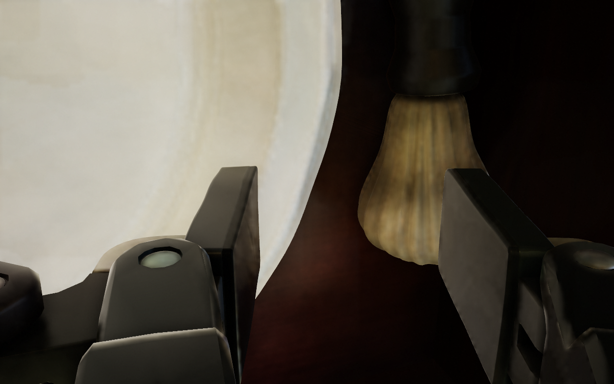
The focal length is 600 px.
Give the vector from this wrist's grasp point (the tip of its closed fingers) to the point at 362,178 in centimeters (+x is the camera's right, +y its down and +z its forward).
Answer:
(1.4, -1.0, 12.3)

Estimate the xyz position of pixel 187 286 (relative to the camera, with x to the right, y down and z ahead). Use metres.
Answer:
(-0.013, 0.010, 0.064)

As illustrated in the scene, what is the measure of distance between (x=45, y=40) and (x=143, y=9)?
0.03m

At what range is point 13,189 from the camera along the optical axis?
165 mm

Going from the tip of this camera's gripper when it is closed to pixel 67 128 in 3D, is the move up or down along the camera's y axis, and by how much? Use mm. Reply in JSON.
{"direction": "up", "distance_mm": 22}

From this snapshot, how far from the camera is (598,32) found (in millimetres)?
181

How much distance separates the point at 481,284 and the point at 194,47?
0.11 metres

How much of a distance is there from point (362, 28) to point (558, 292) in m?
0.17

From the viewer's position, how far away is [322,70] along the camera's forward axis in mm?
164

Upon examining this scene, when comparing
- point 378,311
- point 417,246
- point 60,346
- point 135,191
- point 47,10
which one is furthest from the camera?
point 378,311

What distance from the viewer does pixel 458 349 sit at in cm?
27.1

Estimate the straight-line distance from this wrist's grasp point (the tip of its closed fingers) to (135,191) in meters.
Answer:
0.08

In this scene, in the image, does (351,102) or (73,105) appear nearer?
(73,105)

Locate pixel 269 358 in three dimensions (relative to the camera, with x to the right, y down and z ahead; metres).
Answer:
(-0.016, 0.070, 0.253)

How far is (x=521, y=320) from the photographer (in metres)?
0.08

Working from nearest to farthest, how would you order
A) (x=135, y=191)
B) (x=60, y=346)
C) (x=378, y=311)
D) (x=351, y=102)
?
(x=60, y=346) < (x=135, y=191) < (x=351, y=102) < (x=378, y=311)

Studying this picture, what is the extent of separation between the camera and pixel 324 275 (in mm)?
250

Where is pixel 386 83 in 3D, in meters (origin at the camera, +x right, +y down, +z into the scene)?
(0.030, -0.042, 0.231)

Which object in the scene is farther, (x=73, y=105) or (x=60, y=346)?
(x=73, y=105)

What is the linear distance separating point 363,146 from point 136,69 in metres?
0.10

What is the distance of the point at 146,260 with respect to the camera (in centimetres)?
7.0

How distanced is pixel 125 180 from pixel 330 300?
0.372 feet

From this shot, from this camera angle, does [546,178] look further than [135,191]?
Yes

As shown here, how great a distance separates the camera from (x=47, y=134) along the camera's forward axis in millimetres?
163

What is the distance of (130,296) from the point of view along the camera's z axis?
0.06 m

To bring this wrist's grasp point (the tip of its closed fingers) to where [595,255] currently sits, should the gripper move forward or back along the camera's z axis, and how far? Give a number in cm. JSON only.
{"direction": "back", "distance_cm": 4.6}

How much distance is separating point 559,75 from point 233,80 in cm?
10.7
